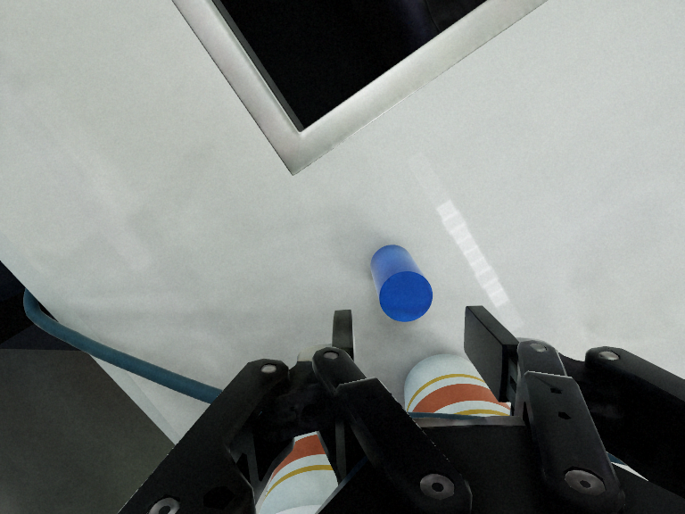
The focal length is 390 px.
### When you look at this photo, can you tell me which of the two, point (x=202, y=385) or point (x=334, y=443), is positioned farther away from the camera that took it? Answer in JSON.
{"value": "point (x=202, y=385)"}

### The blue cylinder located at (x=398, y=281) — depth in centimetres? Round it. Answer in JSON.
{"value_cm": 21}

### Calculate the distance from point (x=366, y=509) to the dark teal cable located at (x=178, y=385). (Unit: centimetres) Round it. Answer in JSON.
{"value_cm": 17}

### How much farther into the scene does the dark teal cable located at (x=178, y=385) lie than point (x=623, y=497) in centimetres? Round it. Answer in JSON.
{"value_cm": 15}

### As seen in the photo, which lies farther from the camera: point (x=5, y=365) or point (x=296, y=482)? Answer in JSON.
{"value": "point (x=5, y=365)"}

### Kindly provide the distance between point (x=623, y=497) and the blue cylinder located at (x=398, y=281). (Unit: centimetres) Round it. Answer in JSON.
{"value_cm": 15}

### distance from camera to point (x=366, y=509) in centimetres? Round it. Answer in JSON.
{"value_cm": 7}

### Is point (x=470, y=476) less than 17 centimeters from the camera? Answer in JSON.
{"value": true}

